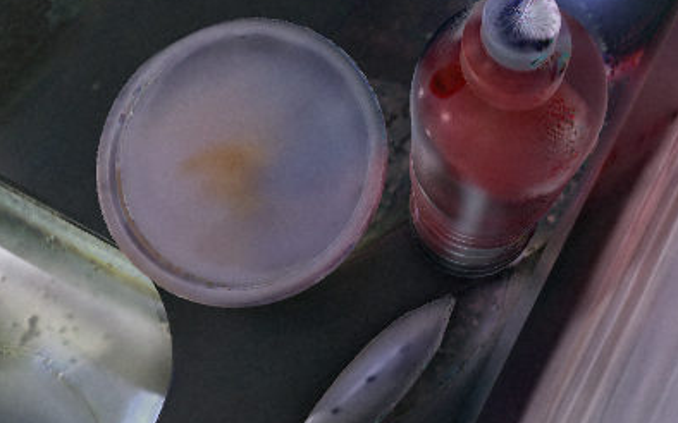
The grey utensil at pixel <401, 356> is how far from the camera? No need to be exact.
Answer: 0.37 m
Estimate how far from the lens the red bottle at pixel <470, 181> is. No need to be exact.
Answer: 0.24 m
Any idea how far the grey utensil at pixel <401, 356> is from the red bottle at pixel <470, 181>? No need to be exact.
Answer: 0.15 m
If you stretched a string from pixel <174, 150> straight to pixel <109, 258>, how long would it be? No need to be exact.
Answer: 0.23 m
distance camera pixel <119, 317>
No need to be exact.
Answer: 0.56 m
